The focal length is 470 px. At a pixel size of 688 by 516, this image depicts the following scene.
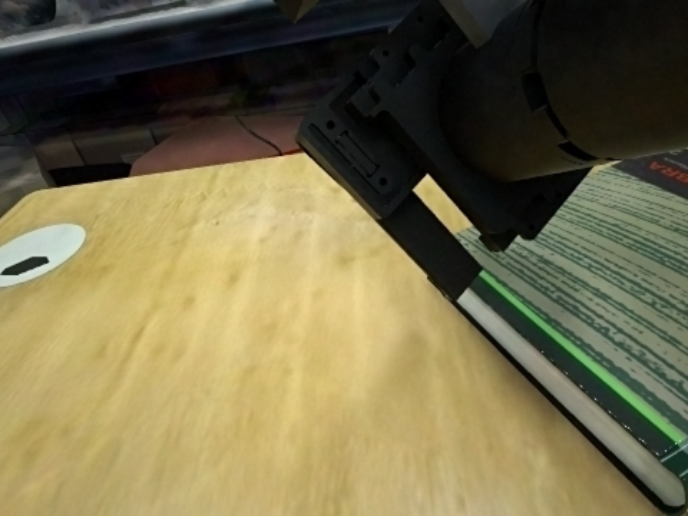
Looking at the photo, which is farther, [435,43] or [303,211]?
[303,211]

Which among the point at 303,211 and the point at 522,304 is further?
the point at 303,211

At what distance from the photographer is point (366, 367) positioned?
29.2 centimetres

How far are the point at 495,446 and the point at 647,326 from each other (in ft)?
0.338

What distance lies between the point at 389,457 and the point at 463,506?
1.71 inches

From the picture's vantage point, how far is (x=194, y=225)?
1.525 feet

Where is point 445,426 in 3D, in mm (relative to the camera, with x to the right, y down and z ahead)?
(55, 91, 251)

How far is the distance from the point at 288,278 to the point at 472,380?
0.549 ft

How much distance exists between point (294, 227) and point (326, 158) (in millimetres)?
255

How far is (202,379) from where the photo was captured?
0.308m

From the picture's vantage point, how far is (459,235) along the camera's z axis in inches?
12.94

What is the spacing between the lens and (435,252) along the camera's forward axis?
20.2cm

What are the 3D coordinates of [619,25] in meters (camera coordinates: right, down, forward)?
(0.058, -0.049, 0.095)

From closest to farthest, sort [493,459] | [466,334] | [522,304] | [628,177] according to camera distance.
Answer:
1. [493,459]
2. [522,304]
3. [466,334]
4. [628,177]

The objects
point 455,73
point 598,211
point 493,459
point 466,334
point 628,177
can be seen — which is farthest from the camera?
point 628,177

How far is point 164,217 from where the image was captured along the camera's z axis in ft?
1.604

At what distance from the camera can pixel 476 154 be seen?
0.540 ft

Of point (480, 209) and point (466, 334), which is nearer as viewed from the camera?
point (480, 209)

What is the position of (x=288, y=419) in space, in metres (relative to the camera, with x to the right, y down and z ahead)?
(-0.032, 0.093, 0.273)

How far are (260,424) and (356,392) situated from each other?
0.058 meters

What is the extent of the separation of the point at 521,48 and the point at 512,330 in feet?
0.580

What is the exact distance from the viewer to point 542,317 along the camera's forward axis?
25.7cm

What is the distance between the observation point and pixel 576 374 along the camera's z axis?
22.5cm
